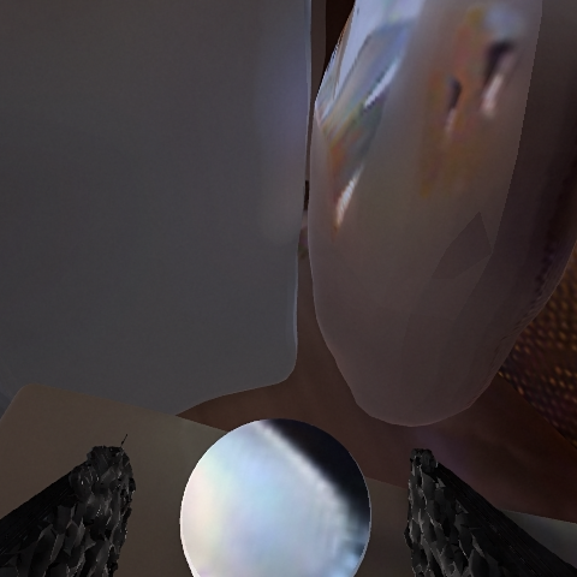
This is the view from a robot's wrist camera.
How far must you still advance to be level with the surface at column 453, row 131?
0.094 m
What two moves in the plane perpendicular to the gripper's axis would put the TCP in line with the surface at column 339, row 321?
right 0.034 m / down 0.050 m
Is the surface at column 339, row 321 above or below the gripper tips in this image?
above
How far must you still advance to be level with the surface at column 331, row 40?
0.403 m
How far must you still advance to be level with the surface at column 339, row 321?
0.164 m
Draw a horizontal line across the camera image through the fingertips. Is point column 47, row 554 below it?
yes
